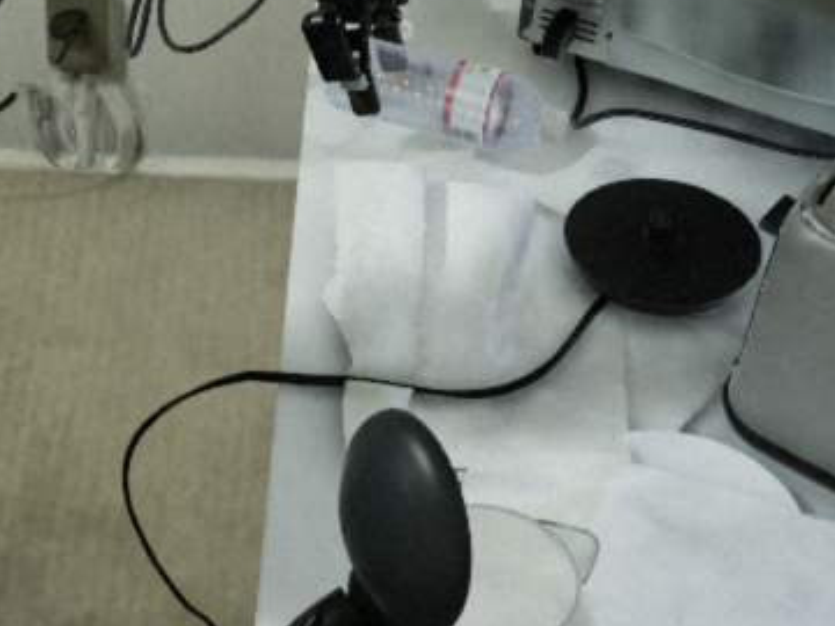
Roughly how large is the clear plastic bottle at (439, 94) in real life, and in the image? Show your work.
Real size ~ 13.0 cm
Endpoints: (373, 77), (541, 122)
Size in pixels = sqrt((541 - 373)**2 + (122 - 77)**2) = 174 px
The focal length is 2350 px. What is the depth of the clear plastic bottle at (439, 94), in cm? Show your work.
Depth = focal length * real size / size in pixels = 2350 * 13.0 / 174 = 175.6 cm
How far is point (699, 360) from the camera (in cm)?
162.0
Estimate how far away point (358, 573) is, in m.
1.177
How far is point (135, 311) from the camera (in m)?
2.780
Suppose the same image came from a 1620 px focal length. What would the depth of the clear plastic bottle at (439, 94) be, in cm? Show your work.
Depth = focal length * real size / size in pixels = 1620 * 13.0 / 174 = 121.0 cm
